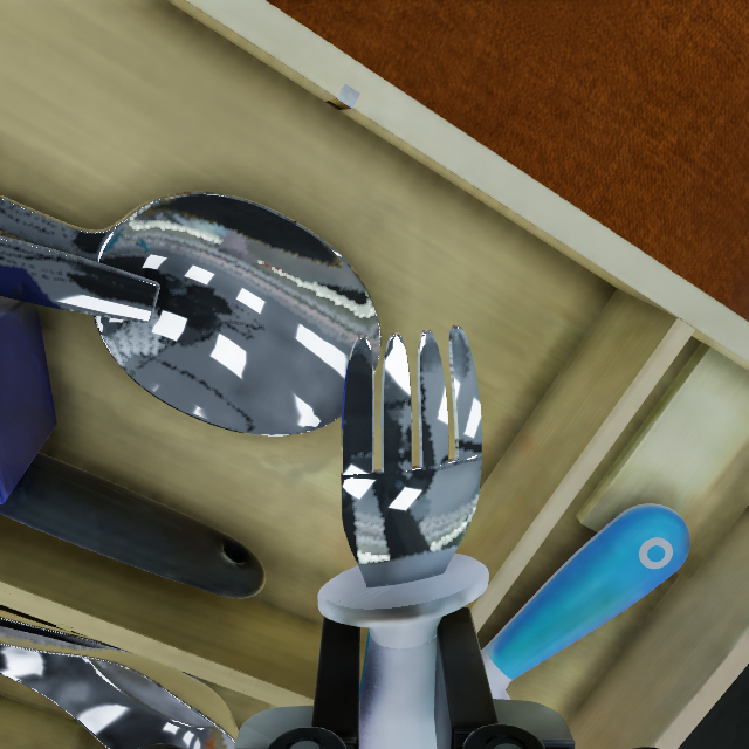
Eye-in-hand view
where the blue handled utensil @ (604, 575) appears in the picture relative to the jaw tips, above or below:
Above
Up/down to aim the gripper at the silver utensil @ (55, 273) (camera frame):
Up
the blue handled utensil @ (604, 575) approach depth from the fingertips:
3.0 inches
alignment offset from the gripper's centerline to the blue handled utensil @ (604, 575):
Right 2.5 inches, then down 0.7 inches
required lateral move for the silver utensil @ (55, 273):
Left
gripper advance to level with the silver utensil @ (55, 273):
1.7 inches
